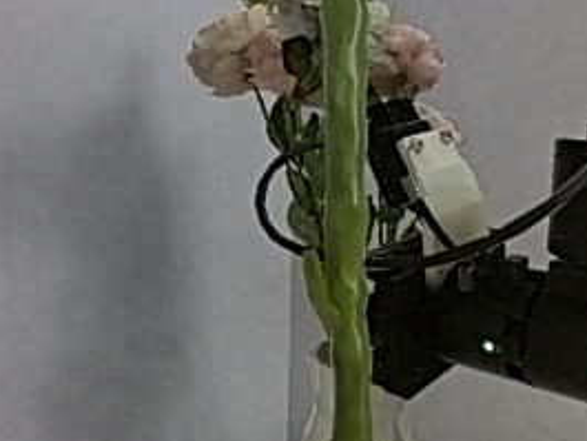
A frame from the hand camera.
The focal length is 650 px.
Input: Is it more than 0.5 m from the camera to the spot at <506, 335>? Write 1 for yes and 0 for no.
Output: 0
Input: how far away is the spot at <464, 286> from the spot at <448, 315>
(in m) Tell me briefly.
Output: Somewhere around 0.020 m.
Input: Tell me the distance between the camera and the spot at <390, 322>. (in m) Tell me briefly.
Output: Approximately 0.306 m.
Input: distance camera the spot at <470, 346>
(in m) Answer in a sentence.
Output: It's roughly 0.302 m from the lens.
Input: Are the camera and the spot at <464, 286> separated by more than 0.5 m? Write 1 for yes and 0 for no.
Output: 0
